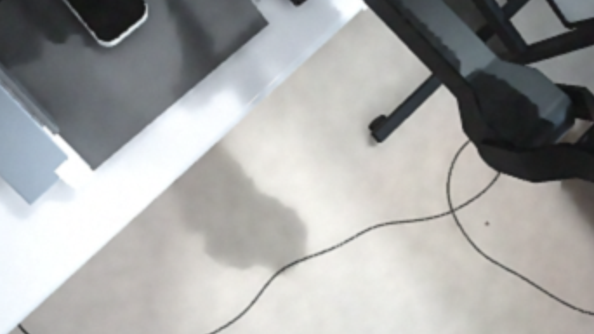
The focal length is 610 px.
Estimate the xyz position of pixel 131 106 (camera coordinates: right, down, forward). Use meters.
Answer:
(-0.171, -0.062, 0.622)

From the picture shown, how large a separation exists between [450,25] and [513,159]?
0.128 metres

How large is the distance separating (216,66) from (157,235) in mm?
804

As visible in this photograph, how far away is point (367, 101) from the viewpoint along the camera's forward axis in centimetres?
150.7

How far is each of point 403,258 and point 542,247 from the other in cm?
41.2

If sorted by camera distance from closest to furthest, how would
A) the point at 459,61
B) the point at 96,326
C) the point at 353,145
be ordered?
1. the point at 459,61
2. the point at 96,326
3. the point at 353,145

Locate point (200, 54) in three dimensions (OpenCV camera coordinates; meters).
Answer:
(-0.101, -0.117, 0.640)

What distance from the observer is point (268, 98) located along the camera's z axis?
1.431 m

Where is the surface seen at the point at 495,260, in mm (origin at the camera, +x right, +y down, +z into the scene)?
(527, 248, 1644)

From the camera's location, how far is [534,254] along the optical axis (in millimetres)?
1679

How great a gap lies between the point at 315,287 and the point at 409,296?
0.847 ft

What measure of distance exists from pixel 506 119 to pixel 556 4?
0.669m

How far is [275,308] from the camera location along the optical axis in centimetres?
146.4

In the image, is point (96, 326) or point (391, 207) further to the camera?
point (391, 207)

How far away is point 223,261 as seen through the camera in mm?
1419

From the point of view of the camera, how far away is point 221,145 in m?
1.403

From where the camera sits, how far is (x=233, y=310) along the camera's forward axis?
4.701 ft

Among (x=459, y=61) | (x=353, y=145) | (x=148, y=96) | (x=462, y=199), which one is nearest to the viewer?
(x=459, y=61)

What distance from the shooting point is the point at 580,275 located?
1.730 metres

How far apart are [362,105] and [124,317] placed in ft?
2.479

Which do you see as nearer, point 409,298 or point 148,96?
point 148,96

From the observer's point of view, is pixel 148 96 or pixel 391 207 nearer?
pixel 148 96

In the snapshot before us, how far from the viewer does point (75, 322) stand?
1.323 metres
